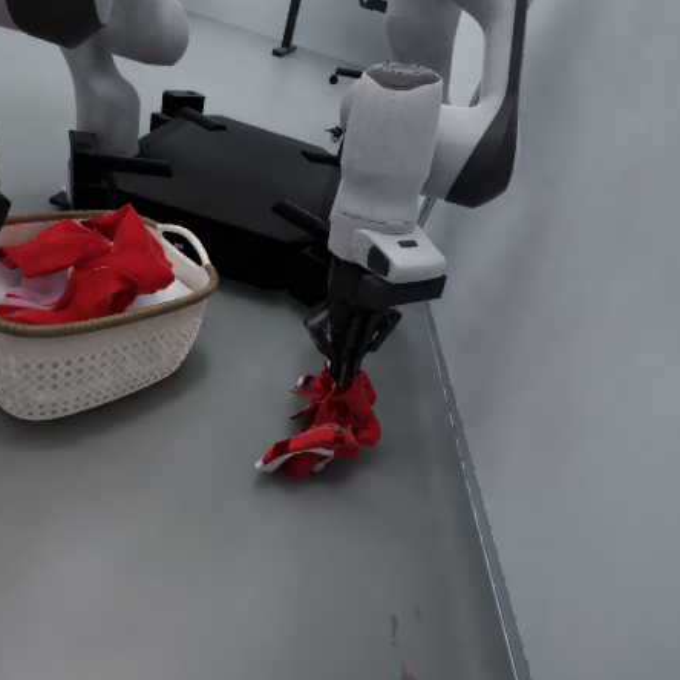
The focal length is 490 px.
### What distance is the spot at (297, 644) from the camera at?
44.5 cm.

### i need the depth for the spot at (524, 575)
45.0 cm.

### What's the z-distance of the spot at (181, 262) from the camera?
65.2 cm.

### What is the distance between the camera and the spot at (388, 579)?
52.9 cm.

### Camera distance of the spot at (538, 94)?
71.5 cm.

### I want the one farther from the camera, the spot at (596, 112) or the spot at (80, 103).
The spot at (80, 103).

### Distance, the spot at (388, 579) to the spot at (80, 103)?
87.7 cm.

